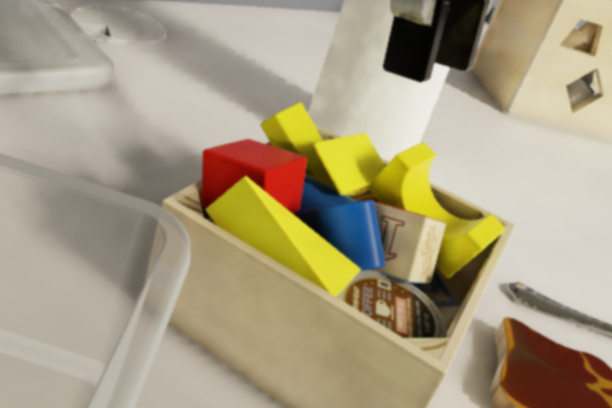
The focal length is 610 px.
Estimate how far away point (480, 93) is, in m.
0.704
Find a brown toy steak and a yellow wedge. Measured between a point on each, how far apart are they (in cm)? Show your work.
Brown toy steak: at (575, 396), depth ≈ 29.5 cm
Yellow wedge: at (251, 204), depth ≈ 24.3 cm
Offset across the image ≈ 18.3 cm
Depth offset = 29.5 − 24.3 = 5.2 cm
Total distance = √(offset across the image² + depth offset²) = √(18.3² + 5.2²) = 19.0 cm
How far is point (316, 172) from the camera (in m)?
0.323
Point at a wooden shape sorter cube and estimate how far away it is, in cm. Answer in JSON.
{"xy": [535, 63], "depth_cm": 63.5}
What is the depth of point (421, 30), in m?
0.265
